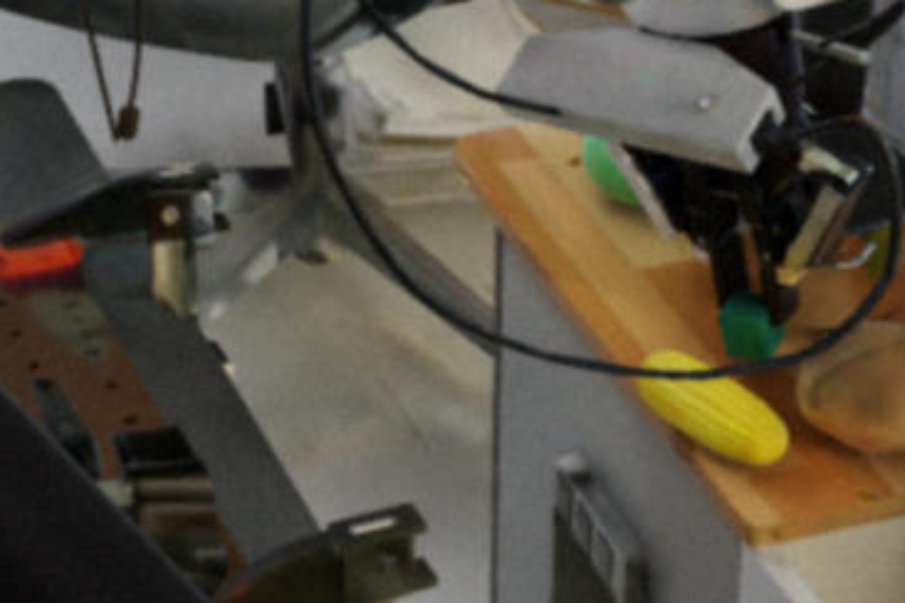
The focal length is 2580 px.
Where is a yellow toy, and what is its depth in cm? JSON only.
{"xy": [720, 421], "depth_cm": 122.5}
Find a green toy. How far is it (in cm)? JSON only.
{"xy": [745, 324], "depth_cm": 128.5}
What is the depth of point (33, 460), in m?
0.51
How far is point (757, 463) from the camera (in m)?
1.22
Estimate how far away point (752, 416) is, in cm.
122.0
